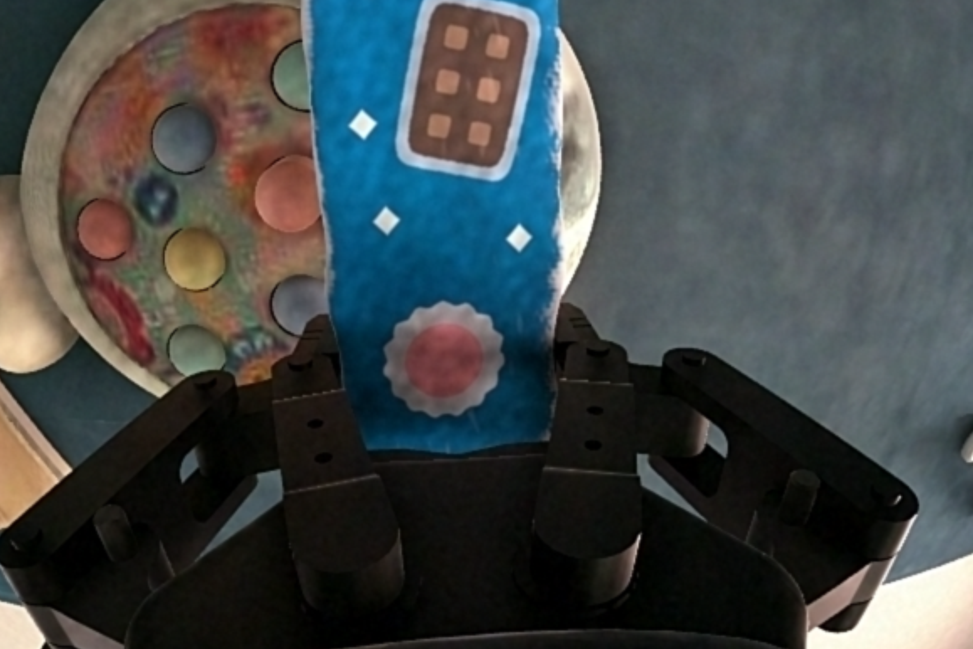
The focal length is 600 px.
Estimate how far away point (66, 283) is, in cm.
19.2
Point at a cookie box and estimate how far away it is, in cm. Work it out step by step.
Pixel: (410, 236)
Edges: (317, 187), (559, 177)
Size in pixels = sqrt((559 - 317)^2 + (187 - 177)^2) = 242 px
Real size: about 4.2 cm
Distance from the camera = focal length * real size / size in pixels = 600 * 4.2 / 242 = 10.4 cm
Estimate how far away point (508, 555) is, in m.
0.069
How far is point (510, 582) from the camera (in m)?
0.065
